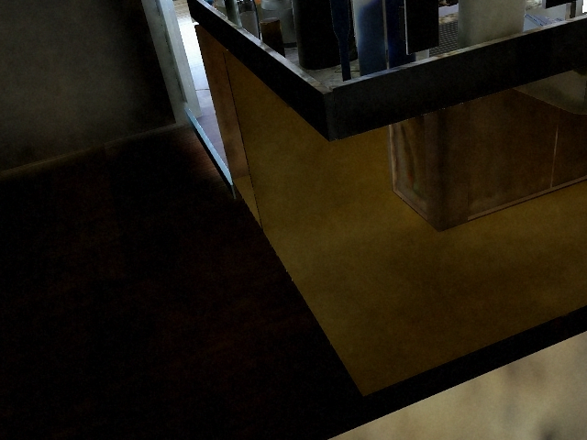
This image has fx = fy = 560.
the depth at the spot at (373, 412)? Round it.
The spot at (373, 412) sits about 1.7 m away.

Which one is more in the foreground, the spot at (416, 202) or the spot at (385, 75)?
It's the spot at (385, 75).

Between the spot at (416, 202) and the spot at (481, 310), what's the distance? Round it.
Roughly 0.7 m.

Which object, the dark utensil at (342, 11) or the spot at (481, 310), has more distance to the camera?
Farther: the spot at (481, 310)

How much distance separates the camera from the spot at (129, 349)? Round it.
2.1 m or so.

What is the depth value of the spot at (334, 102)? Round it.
I'd estimate 1.1 m.

